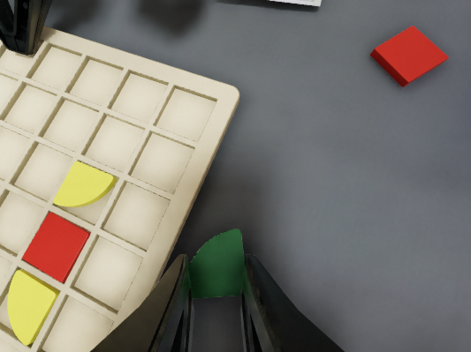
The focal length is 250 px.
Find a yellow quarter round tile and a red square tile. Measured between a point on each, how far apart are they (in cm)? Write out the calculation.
Yellow quarter round tile: pixel (37, 297), depth ≈ 11.4 cm
Red square tile: pixel (410, 64), depth ≈ 12.5 cm
Difference in the image plane ≈ 21.5 cm
Depth difference = 12.5 - 11.4 = 1.1 cm
Total distance = √(difference in the image plane² + depth difference²) = √(21.5² + 1.1²) = 21.5 cm
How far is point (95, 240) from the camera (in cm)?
12.1
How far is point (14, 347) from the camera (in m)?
0.111
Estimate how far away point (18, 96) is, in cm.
15.0
